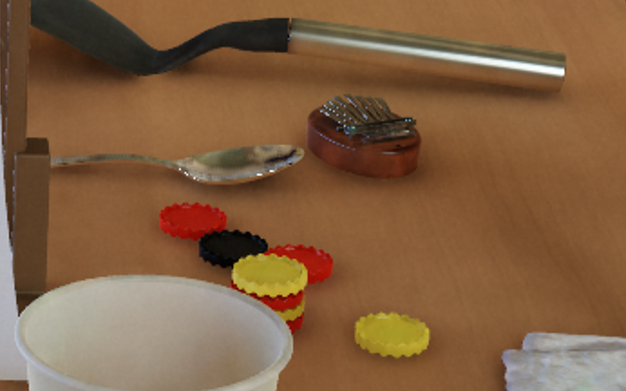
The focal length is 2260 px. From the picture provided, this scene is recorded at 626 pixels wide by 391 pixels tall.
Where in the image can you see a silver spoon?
(203, 171)

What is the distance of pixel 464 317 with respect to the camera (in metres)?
1.005

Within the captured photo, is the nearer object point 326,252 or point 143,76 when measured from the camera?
point 326,252

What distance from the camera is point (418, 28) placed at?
4.520 ft

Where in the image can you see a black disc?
(228, 254)

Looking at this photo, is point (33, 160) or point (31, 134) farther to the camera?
point (31, 134)

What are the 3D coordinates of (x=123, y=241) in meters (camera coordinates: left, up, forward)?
(0.088, -0.022, 1.054)

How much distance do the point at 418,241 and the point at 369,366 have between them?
0.450 ft

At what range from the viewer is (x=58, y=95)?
1226 mm

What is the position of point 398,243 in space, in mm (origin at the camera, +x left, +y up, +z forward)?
(-41, -23, 1076)

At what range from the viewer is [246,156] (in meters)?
1.144

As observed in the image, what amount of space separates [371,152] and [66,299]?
0.416 meters

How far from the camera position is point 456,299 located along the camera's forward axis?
3.354 feet

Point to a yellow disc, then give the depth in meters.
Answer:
(369,330), 0.977 meters

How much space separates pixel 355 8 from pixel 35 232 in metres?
0.510

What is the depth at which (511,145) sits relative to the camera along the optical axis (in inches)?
47.47

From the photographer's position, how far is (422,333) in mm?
977

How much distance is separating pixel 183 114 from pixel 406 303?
24.4 cm

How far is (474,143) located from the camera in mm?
1204

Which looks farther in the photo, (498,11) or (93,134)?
(498,11)

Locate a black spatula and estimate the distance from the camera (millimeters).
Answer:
[462, 60], 1272 millimeters
